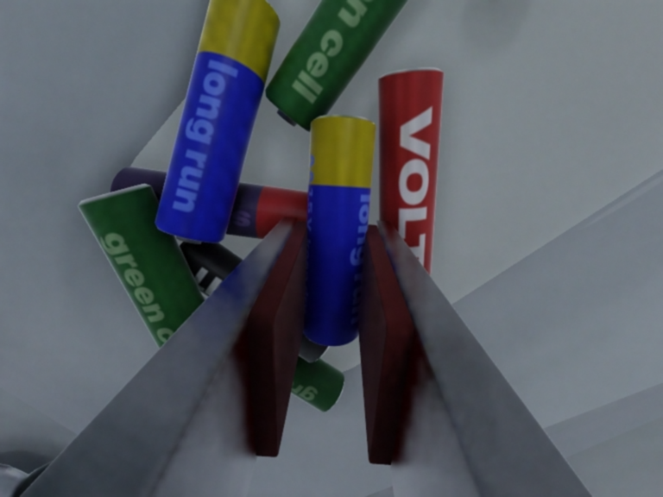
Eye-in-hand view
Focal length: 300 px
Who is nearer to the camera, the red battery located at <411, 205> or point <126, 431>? point <126, 431>
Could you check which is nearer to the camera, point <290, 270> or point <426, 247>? point <290, 270>
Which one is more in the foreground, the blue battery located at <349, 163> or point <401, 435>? point <401, 435>
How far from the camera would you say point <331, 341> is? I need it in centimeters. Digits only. 7
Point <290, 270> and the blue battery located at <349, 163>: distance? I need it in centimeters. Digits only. 3
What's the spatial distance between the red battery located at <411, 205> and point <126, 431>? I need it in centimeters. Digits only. 6
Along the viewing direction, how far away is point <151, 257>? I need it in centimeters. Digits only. 6
